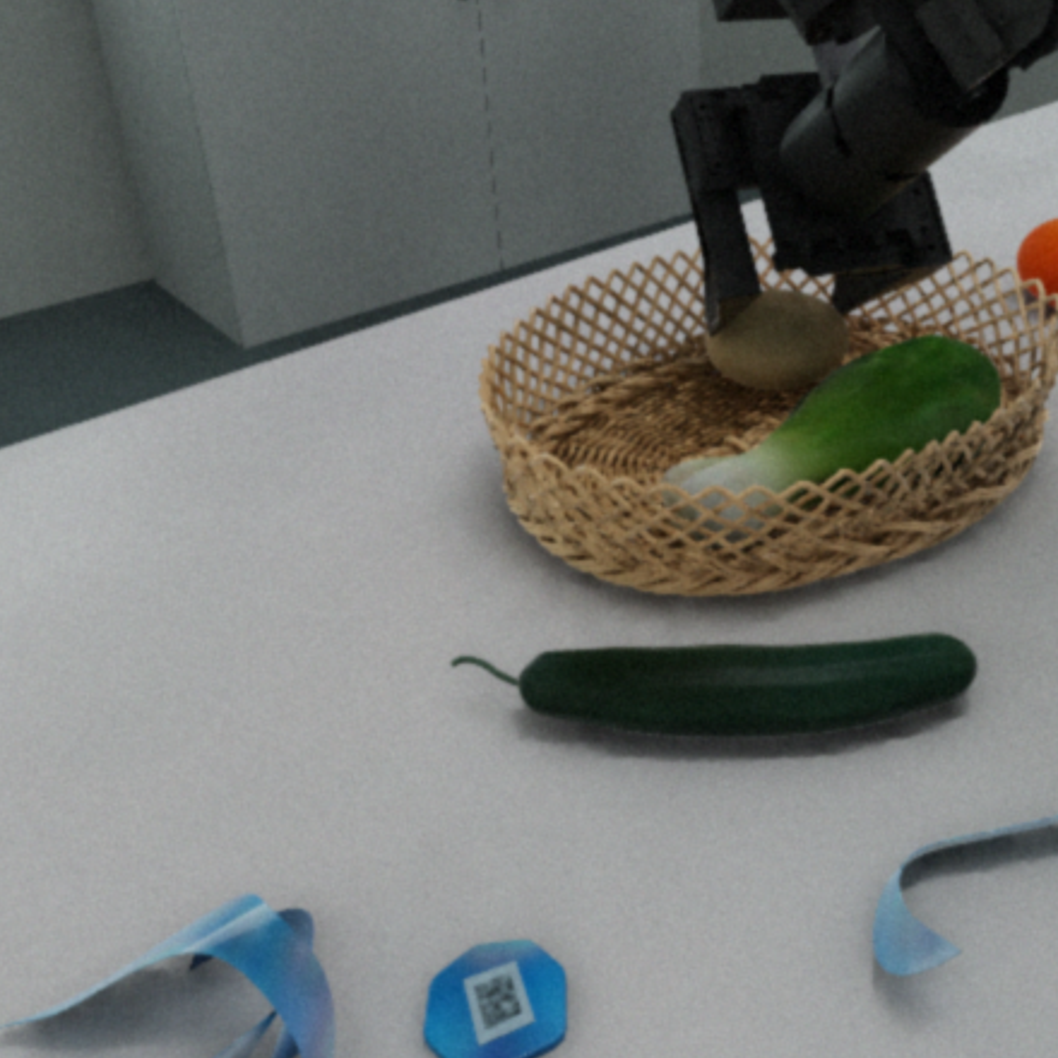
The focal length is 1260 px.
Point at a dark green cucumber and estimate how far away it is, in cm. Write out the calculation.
Position in the image: (700, 676)
Opposite edges: (524, 699), (973, 679)
Apparent span = √((973 - 524)² + (699 - 679)²) = 449 px
Actual span ≈ 16.3 cm
Distance from the camera = focal length × actual span / apparent span = 1260 × 16.3 / 449 = 45.7 cm
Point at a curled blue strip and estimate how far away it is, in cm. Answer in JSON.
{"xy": [287, 975], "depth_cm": 32.7}
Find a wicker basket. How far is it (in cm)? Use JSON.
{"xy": [628, 424], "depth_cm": 64.9}
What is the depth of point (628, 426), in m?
0.641
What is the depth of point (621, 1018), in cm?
36.0
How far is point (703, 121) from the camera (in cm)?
59.4
